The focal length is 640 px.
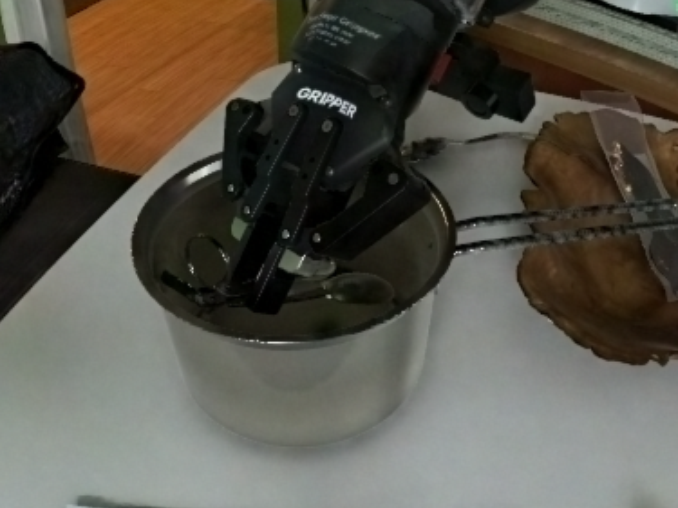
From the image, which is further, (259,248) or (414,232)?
(414,232)

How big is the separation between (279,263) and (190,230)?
0.307 feet

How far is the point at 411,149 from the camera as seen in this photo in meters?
0.577

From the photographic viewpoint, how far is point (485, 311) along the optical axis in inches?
17.02

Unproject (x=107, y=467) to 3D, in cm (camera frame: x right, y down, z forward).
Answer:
(-13.4, 12.1, 33.6)

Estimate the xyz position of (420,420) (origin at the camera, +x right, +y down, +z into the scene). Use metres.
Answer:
(0.047, 0.098, 0.364)

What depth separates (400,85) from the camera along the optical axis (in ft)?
0.974

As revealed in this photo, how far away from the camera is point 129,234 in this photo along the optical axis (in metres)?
0.500

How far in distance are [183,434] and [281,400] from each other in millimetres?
84

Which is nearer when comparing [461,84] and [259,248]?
[259,248]

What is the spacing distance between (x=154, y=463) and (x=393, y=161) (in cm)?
21.3

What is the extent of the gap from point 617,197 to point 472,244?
8.93 inches

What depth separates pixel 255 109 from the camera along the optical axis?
1.122ft

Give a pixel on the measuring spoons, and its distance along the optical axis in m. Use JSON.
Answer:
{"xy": [212, 295], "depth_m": 0.316}

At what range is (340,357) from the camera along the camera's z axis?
0.967ft

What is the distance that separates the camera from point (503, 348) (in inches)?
15.99

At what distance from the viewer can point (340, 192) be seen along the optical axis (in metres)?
0.333
